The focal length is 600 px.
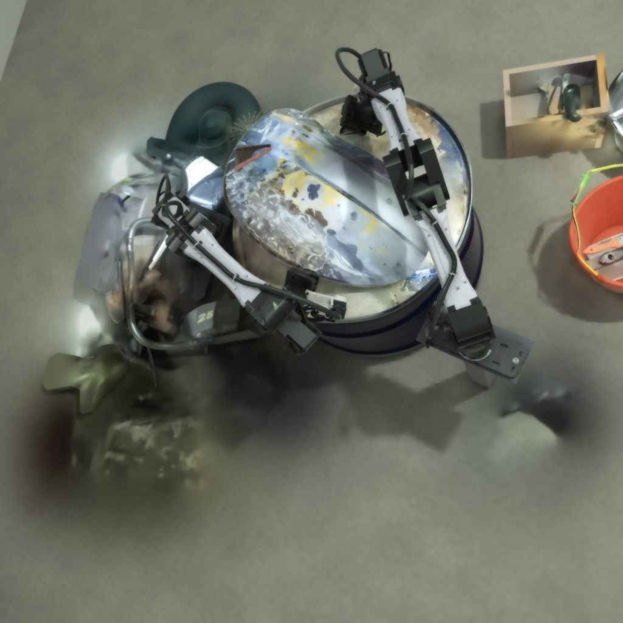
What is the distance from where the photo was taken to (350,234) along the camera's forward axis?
132.6cm

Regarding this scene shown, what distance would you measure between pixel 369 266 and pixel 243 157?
1.278 ft

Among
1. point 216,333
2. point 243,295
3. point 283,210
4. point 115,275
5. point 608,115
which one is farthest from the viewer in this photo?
point 115,275

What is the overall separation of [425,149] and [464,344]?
1.265 ft

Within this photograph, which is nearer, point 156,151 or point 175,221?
point 175,221

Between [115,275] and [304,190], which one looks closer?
[304,190]

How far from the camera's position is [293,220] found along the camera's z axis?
1.33m

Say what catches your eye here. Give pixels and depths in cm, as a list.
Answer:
- green tarpaulin (92, 371): 192.8 cm
- curved metal tube (142, 336): 184.0 cm

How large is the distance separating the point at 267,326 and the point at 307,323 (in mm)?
109

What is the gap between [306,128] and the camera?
1.38 m

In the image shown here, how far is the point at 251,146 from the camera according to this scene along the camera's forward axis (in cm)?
138.2

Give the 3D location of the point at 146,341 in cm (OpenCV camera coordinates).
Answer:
(-51.2, 9.1, 184.5)

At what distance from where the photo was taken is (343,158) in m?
1.36

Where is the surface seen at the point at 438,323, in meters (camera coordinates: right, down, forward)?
(0.270, 0.027, 1.267)

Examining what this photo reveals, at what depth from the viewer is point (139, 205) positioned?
7.181ft

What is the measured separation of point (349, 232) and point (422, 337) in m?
0.28

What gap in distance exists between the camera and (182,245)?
1144 mm

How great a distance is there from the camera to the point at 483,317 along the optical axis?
1.12 metres
